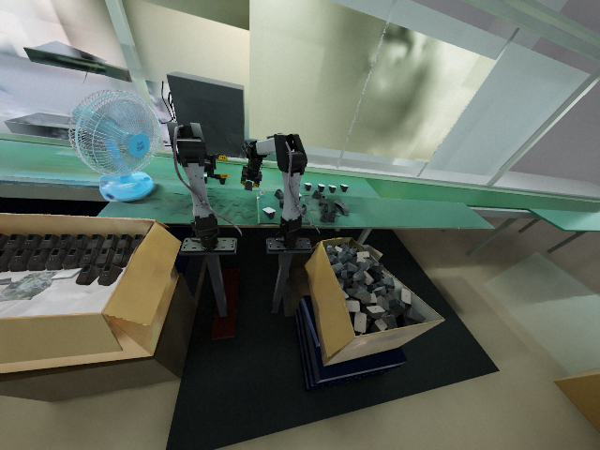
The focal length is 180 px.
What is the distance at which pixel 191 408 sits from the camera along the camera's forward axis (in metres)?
0.91

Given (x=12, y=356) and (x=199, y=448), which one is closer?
(x=12, y=356)

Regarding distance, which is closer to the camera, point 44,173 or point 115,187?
point 115,187

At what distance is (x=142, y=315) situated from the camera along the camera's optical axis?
53.1 cm

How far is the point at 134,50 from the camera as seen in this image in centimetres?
93.4

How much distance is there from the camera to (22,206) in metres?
1.13

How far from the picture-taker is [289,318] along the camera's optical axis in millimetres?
1307

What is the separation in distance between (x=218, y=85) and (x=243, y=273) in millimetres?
1290

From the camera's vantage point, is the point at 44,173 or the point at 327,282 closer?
the point at 327,282

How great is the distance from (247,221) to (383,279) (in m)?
0.74

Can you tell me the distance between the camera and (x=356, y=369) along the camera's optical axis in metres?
0.90

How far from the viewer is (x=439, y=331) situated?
1.45 metres

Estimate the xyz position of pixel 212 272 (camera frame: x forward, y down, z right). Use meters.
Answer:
(0.863, 0.223, -0.413)

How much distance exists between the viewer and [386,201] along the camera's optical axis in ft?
4.38

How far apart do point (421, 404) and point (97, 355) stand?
1614 mm

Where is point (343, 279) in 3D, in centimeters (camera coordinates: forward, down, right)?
(83.9, 25.1, 20.0)

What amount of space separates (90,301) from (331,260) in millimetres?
862
